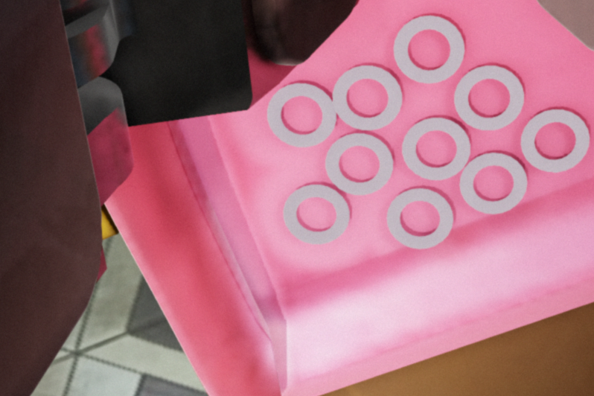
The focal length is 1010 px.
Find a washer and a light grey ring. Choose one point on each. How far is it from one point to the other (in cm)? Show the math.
Washer: at (370, 185), depth ≈ 19.7 cm
Light grey ring: at (530, 150), depth ≈ 19.4 cm
Difference in the image plane ≈ 3.1 cm
Depth difference = 19.7 - 19.4 = 0.3 cm
Straight-line distance = √(difference in the image plane² + depth difference²) = √(3.1² + 0.3²) = 3.1 cm
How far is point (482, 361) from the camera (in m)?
0.217
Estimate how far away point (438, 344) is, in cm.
21.0
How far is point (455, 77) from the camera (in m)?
0.191
